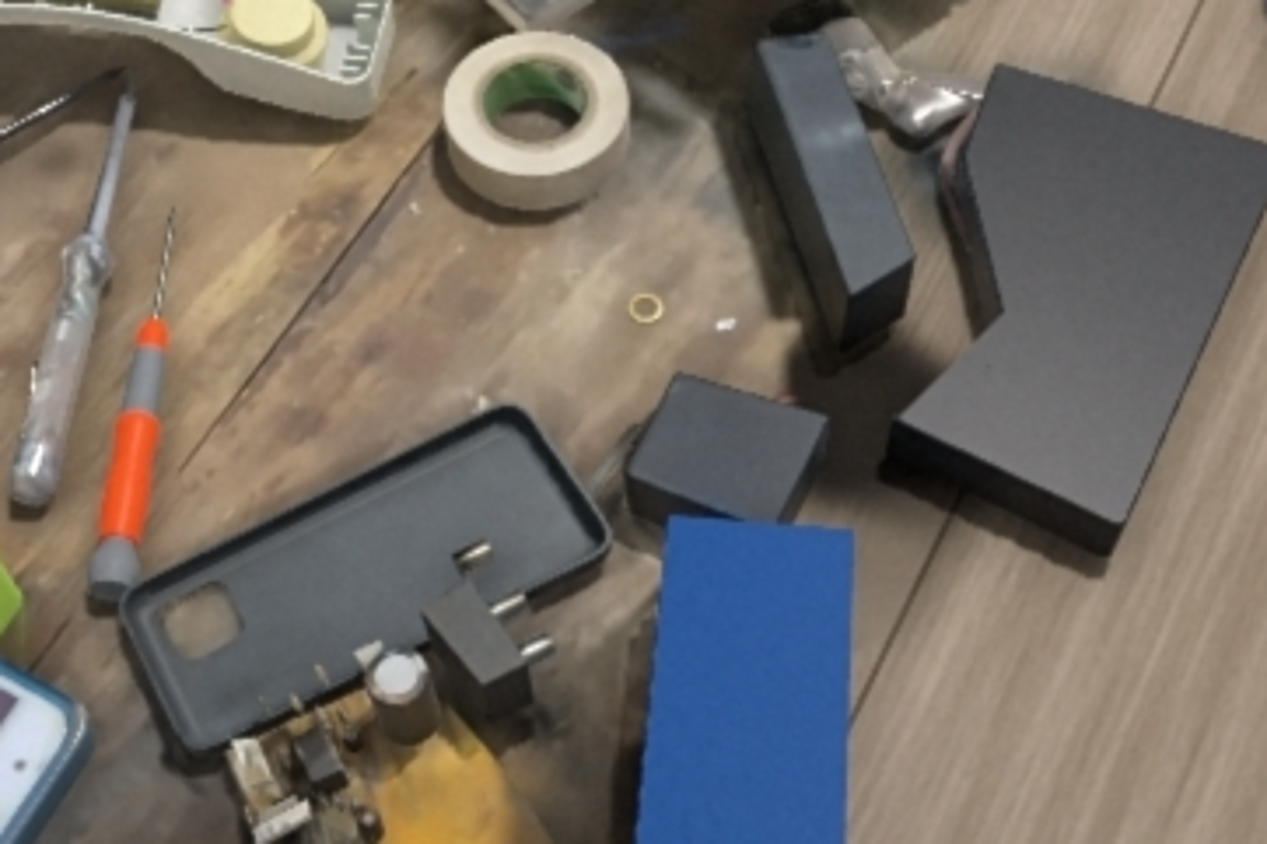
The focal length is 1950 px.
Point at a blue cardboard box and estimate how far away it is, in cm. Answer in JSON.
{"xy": [712, 737], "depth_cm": 48.6}
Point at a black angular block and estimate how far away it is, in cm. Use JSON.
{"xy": [1090, 362], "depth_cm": 56.3}
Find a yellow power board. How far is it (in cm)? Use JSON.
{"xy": [362, 782], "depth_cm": 52.5}
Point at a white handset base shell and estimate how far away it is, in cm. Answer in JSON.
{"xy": [323, 54], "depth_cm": 66.4}
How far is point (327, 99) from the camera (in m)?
0.650
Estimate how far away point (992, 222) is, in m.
0.591
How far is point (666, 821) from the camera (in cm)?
47.5
